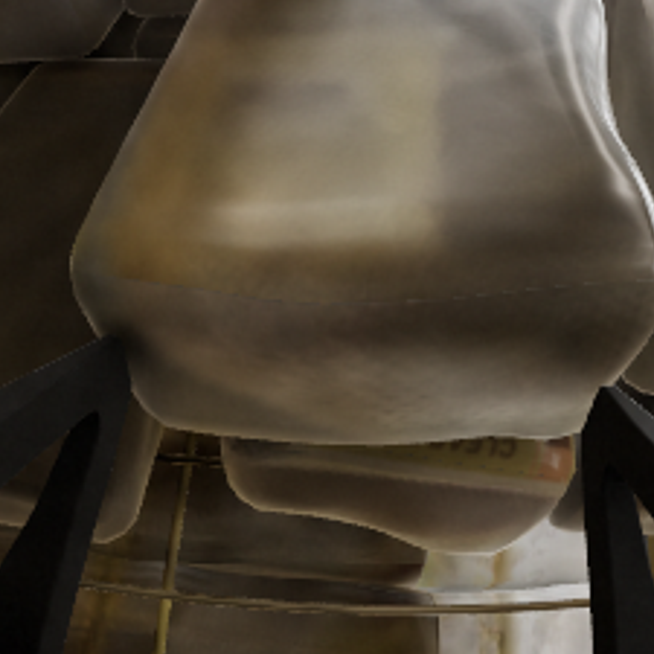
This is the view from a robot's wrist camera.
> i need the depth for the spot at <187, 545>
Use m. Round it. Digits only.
0.27
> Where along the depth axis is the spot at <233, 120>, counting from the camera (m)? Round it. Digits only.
0.12
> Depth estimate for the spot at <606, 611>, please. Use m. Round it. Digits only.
0.09
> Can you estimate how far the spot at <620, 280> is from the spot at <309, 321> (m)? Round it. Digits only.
0.05
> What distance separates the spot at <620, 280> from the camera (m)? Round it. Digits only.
0.10
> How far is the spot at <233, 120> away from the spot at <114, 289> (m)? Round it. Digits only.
0.04
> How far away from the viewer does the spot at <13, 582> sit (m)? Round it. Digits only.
0.09
